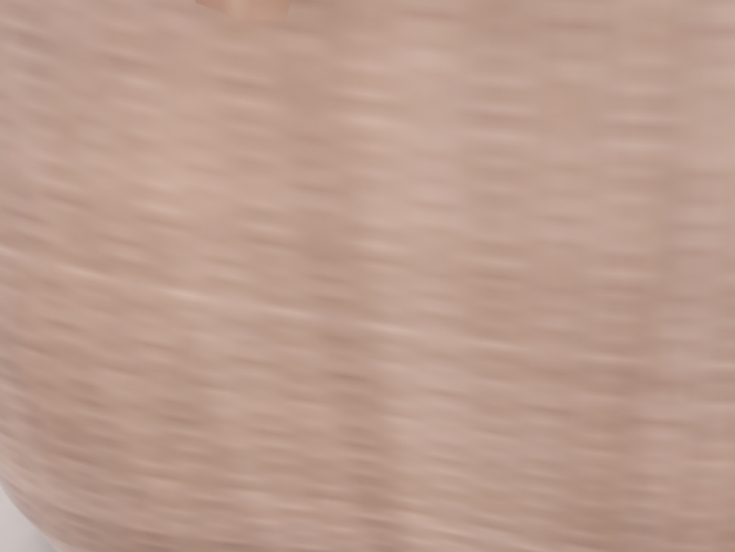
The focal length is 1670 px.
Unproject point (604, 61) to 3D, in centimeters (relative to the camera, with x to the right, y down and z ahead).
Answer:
(7.1, -6.5, 50.2)

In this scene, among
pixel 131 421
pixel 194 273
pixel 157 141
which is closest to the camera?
pixel 157 141

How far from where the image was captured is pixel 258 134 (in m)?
0.554

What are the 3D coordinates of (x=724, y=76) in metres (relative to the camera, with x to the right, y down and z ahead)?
(0.108, -0.060, 0.503)

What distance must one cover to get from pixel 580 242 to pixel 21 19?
0.204 meters

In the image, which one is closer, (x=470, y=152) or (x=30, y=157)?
(x=470, y=152)

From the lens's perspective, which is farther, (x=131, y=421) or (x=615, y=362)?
(x=131, y=421)

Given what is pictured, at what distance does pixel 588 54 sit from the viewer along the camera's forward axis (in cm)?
50.2

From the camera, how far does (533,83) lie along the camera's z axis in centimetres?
51.1

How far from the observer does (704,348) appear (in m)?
0.567

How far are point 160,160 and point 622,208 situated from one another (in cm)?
16.1

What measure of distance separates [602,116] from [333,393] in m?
0.175

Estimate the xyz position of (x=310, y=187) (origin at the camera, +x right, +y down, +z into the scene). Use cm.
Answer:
(-1.9, -3.0, 56.1)

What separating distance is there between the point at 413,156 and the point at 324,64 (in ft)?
0.137

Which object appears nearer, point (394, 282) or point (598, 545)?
point (394, 282)

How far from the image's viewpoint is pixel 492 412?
0.613 m

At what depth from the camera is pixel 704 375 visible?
575 mm

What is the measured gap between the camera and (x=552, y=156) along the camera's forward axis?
52.6 cm

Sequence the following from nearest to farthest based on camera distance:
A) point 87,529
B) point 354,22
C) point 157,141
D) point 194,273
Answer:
point 354,22
point 157,141
point 194,273
point 87,529

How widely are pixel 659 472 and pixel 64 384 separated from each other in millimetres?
245

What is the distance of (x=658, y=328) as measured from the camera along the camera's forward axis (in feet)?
1.847

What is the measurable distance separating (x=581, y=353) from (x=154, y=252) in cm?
15.9

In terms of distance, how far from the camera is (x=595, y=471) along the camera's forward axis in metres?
0.619
